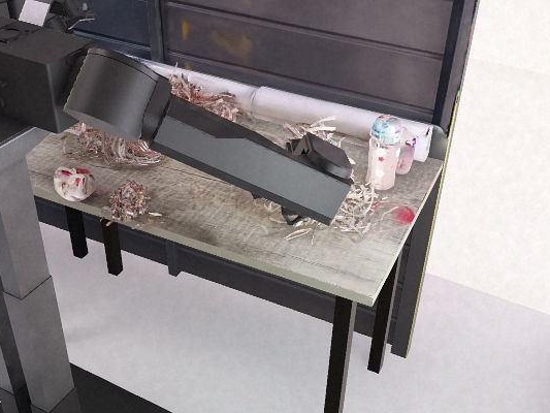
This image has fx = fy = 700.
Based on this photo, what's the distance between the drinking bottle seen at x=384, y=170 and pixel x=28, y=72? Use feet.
3.1 feet or so.
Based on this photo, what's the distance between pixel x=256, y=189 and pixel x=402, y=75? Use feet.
2.8 feet or so.
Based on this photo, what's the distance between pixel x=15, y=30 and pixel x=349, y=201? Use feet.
2.7 feet or so.
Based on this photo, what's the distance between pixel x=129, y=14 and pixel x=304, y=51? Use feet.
1.9 feet or so.
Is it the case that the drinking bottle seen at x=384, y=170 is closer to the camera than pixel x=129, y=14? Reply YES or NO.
YES
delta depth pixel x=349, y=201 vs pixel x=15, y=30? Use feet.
Just about 1.7 feet.
